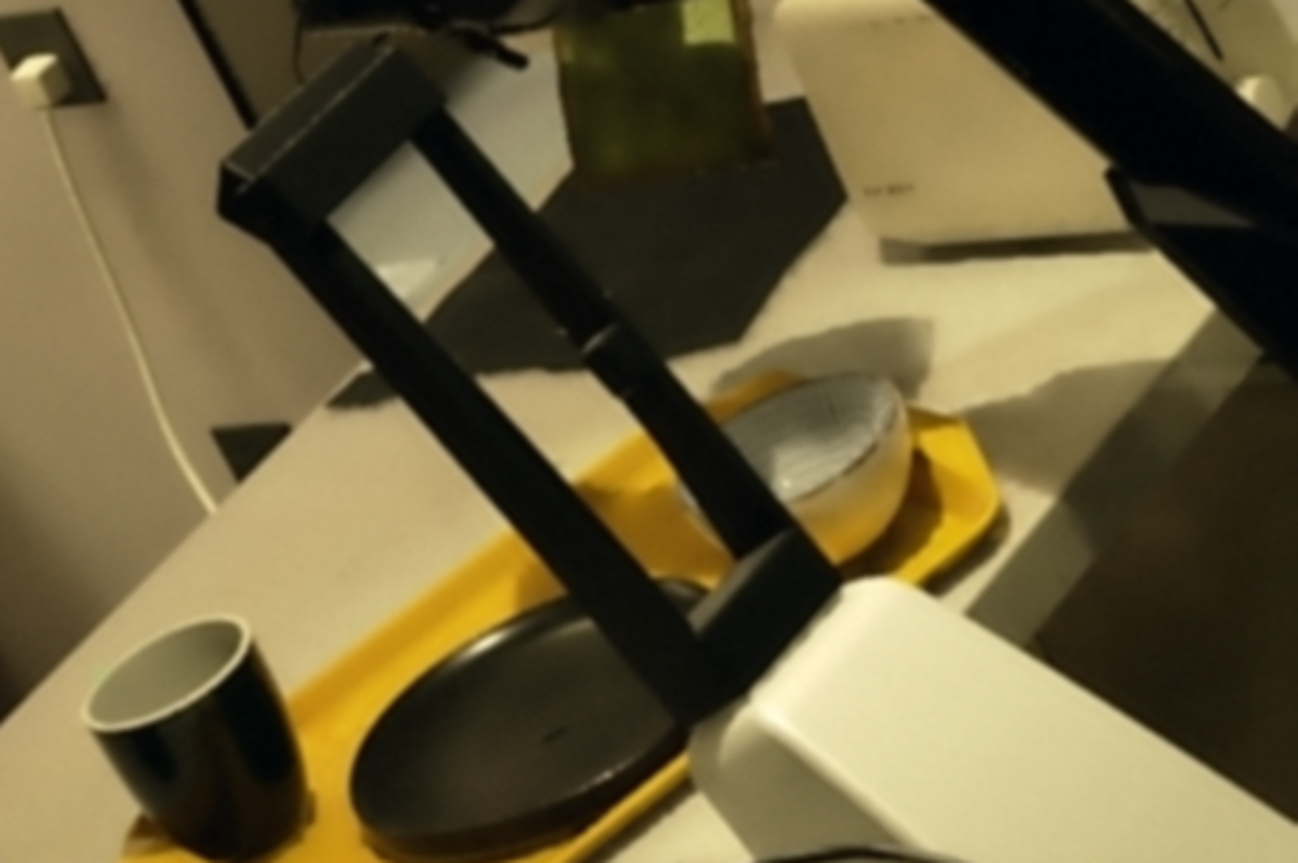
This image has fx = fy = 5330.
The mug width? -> 0.09m
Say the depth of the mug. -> 2.52m
